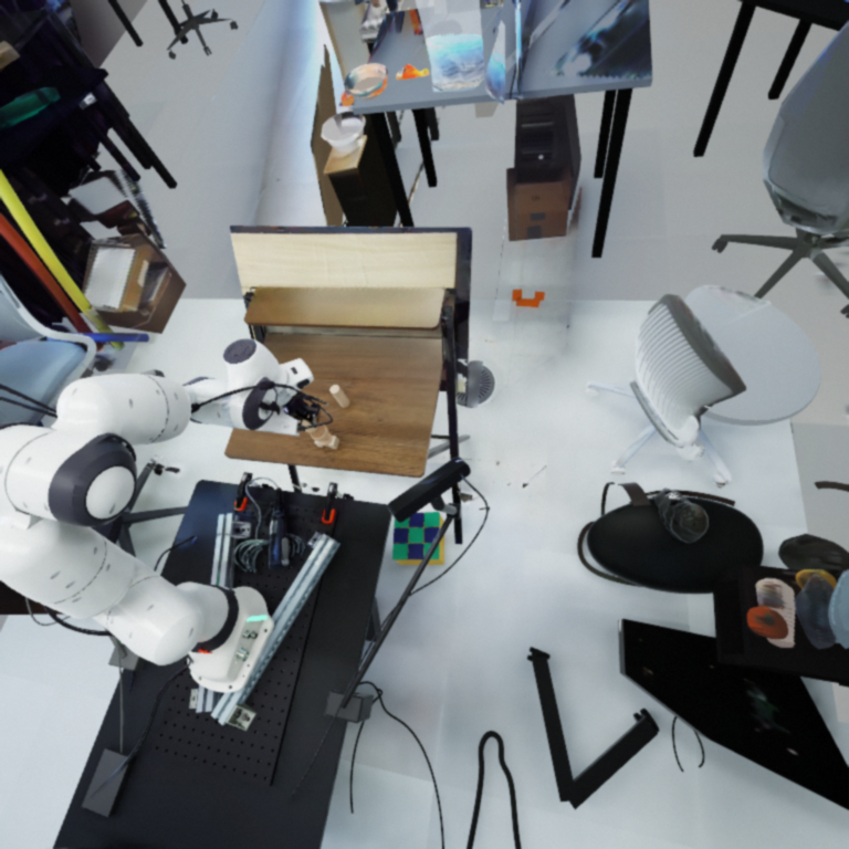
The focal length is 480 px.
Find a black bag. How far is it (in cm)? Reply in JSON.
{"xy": [689, 541], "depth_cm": 155.4}
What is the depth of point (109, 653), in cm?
198.7
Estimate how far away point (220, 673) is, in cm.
102.6
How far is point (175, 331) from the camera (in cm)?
272.3
